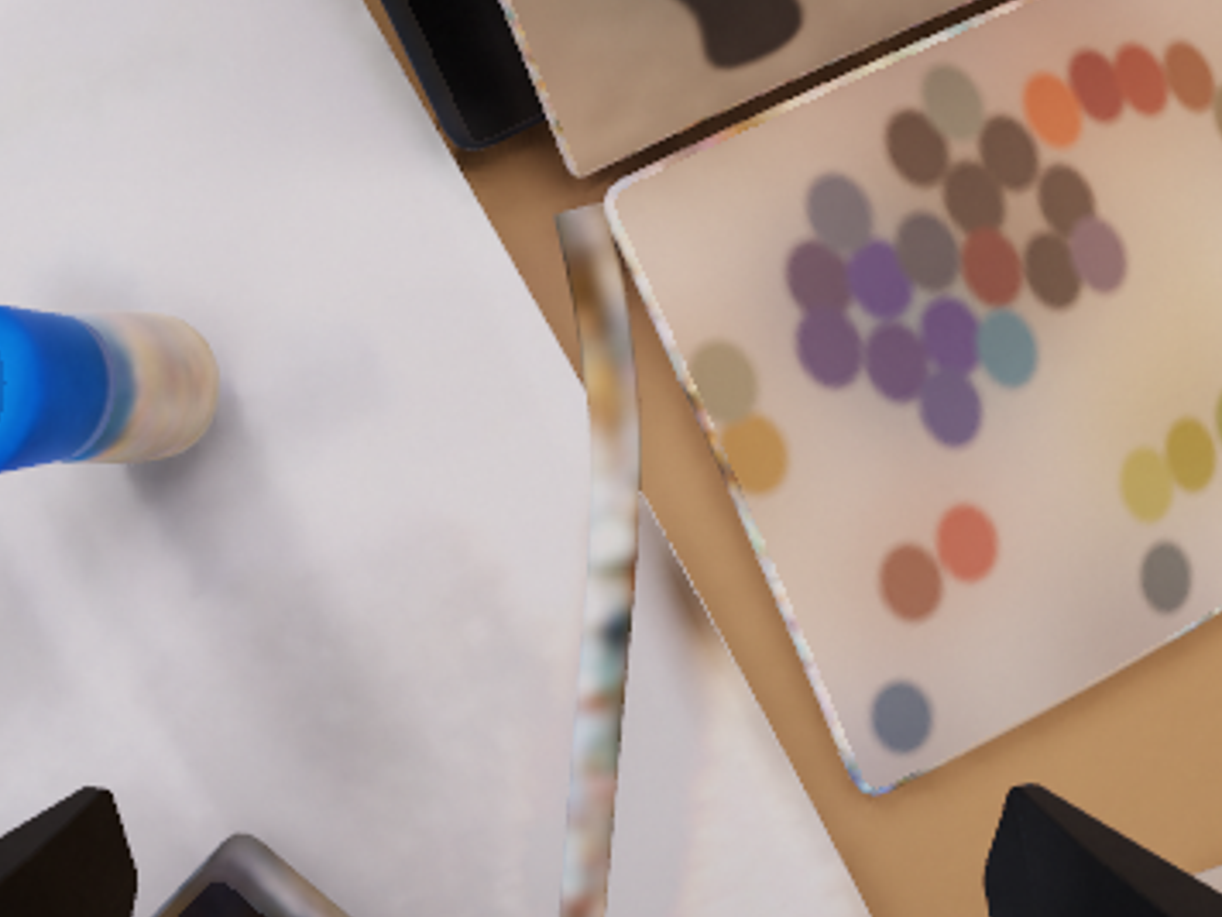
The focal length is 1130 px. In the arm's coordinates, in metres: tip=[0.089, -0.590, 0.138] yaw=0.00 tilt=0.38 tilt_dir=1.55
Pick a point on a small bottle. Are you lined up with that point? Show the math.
Small bottle: pixel (183, 400)
Spot straight below the gripper: (556, 630)
Error right in the picture ≈ -0.063 m
Error up in the picture ≈ 0.043 m
Picture right, in the arm's axes = (cos(yaw), sin(yaw)) = (cos(0.00), sin(0.00)) = (1.000, 0.000)
Picture up, in the arm's axes = (-sin(yaw), cos(yaw)) = (0.000, 1.000)
Move = error right * picture right + error up * picture up = -0.063 * (1.000, 0.000) + 0.043 * (0.000, 1.000) = (-0.063, 0.043) m
Goal = tip + move = (0.089, -0.590) + (-0.063, 0.043) = (0.026, -0.547) m
Length of the move = sqrt((-0.063)^2 + 0.043^2) = 0.076 m
Lined up (within 0.02 m)? 0.076 >= 0.02, so no
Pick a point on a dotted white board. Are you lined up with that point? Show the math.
Dotted white board: pixel (935, 420)
Spot straight below the gripper: (556, 630)
Error right in the picture ≈ 0.072 m
Error up in the picture ≈ 0.038 m
Picture right, in the arm's axes = (cos(yaw), sin(yaw)) = (cos(0.00), sin(0.00)) = (1.000, 0.000)
Picture up, in the arm's axes = (-sin(yaw), cos(yaw)) = (0.000, 1.000)
Move = error right * picture right + error up * picture up = 0.072 * (1.000, 0.000) + 0.038 * (0.000, 1.000) = (0.072, 0.038) m
Goal = tip + move = (0.089, -0.590) + (0.072, 0.038) = (0.161, -0.552) m
Length of the move = sqrt(0.072^2 + 0.038^2) = 0.081 m
Lined up (within 0.02 m)? 0.081 >= 0.02, so no
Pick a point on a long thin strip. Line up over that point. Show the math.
Long thin strip: pixel (605, 345)
Spot straight below the gripper: (556, 630)
Error right in the picture ≈ 0.010 m
Error up in the picture ≈ 0.053 m
Picture right, in the arm's axes = (cos(yaw), sin(yaw)) = (cos(0.00), sin(0.00)) = (1.000, 0.000)
Picture up, in the arm's axes = (-sin(yaw), cos(yaw)) = (0.000, 1.000)
Move = error right * picture right + error up * picture up = 0.010 * (1.000, 0.000) + 0.053 * (0.000, 1.000) = (0.010, 0.053) m
Goal = tip + move = (0.089, -0.590) + (0.010, 0.053) = (0.099, -0.537) m
Length of the move = sqrt(0.010^2 + 0.053^2) = 0.054 m
Lined up already (within 0.02 m)? 0.054 >= 0.02, so no
